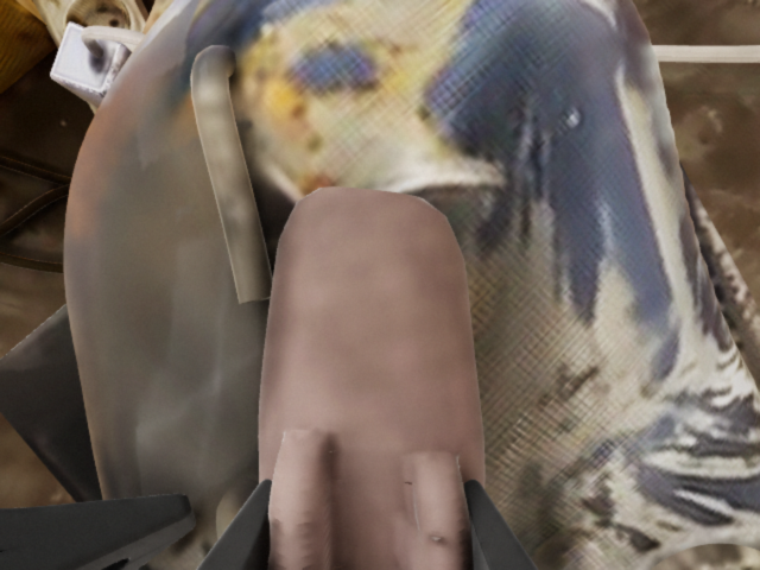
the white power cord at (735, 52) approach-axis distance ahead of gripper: 21 centimeters
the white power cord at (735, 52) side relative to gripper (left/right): right
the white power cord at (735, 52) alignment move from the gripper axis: 16 centimeters right and 5 centimeters up
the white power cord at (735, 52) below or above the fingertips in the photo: above
